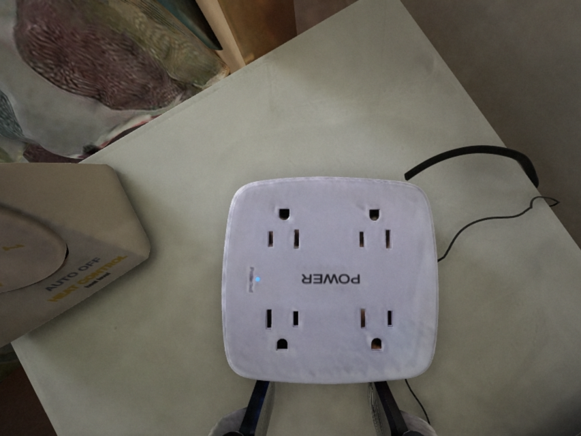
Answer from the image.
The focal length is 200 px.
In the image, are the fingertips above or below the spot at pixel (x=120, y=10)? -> Below.
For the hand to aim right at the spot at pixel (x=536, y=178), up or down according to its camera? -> Up.
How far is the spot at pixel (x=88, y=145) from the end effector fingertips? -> Approximately 14.2 inches.
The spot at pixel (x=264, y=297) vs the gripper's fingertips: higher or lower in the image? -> Higher.
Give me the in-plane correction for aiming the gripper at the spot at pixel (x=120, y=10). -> 7.0 inches to the left / 10.9 inches up.
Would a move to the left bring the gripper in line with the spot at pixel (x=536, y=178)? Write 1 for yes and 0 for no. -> 0
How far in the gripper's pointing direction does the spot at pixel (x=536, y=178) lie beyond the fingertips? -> Approximately 1.2 inches.
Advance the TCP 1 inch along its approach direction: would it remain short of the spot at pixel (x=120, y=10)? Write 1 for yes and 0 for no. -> 1
